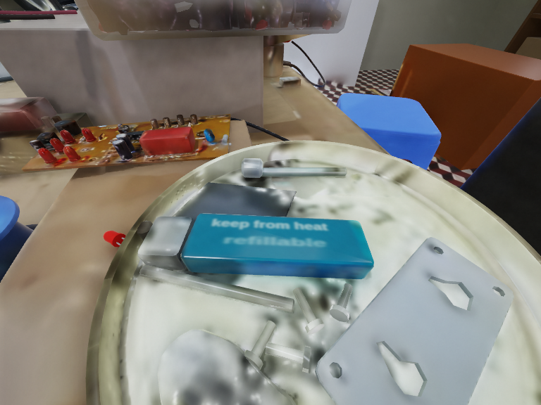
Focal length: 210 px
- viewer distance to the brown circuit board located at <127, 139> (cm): 13
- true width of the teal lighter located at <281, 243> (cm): 2
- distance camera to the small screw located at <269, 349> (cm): 6
